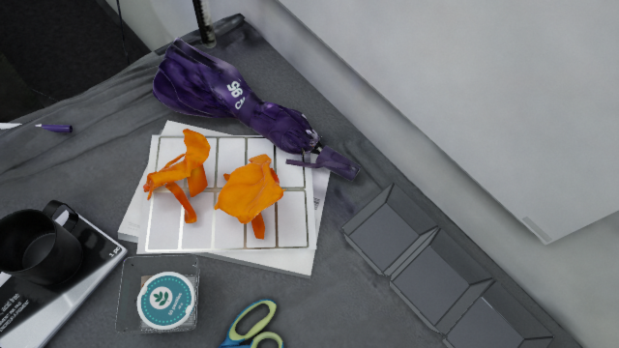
Give the depth of the clear compartment organizer @ (470, 310) relative to the camera. Use inches. Format: JSON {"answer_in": 26.1}
What is the distance between the camera and point (596, 330) (inches)? Format: JSON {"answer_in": 24.1}
Check whether the distance from the camera to the purple umbrella @ (194, 87) exceeds 13in. Format: JSON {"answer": true}
How far does the black mug @ (56, 252) sit from the clear compartment organizer @ (470, 310) (inches)? Format: JSON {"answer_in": 23.8}
Tell me the distance from the camera to the black mug @ (56, 252). Use inches. Format: JSON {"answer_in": 21.1}
